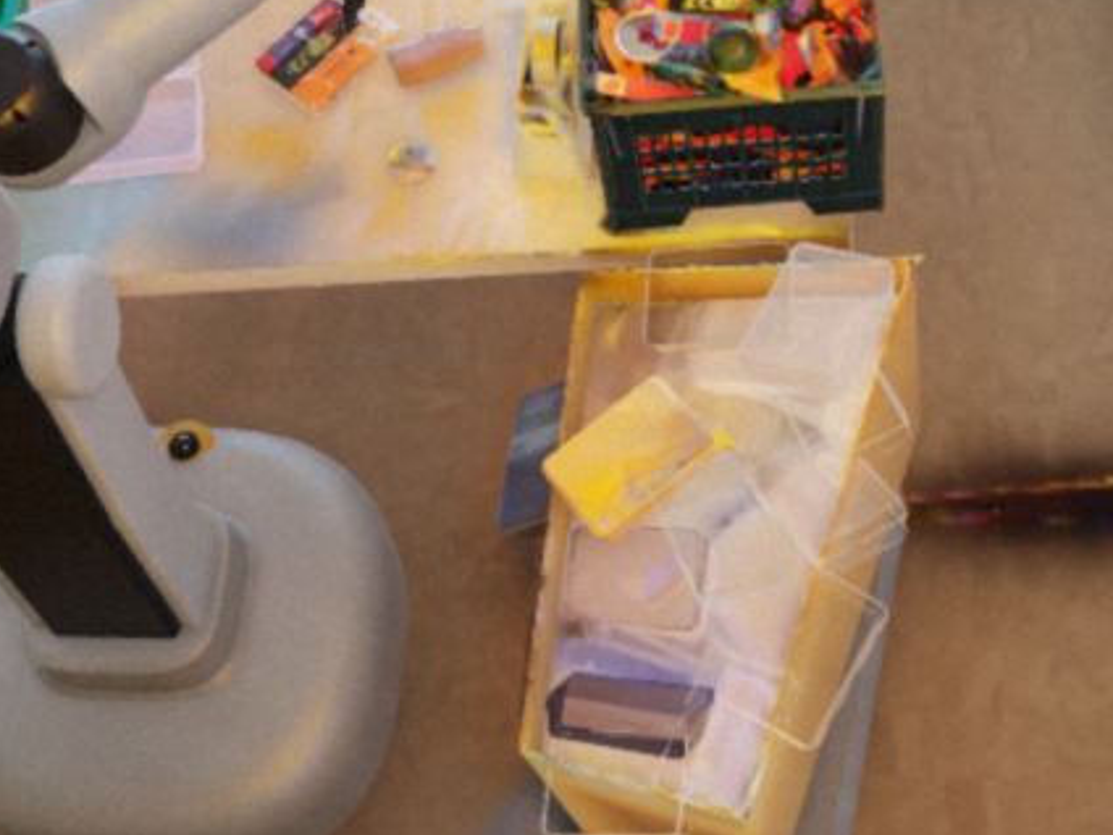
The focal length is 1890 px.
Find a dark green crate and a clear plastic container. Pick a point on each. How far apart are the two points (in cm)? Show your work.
Dark green crate: at (854, 108), depth ≈ 188.6 cm
Clear plastic container: at (817, 303), depth ≈ 191.7 cm
Offset in the image plane ≈ 19.5 cm
Depth offset = 191.7 - 188.6 = 3.1 cm
Straight-line distance = sqrt(offset in the image plane^2 + depth offset^2) = sqrt(19.5^2 + 3.1^2) = 19.7 cm
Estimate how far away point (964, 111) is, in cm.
290.0
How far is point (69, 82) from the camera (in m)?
1.481
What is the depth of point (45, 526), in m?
2.031
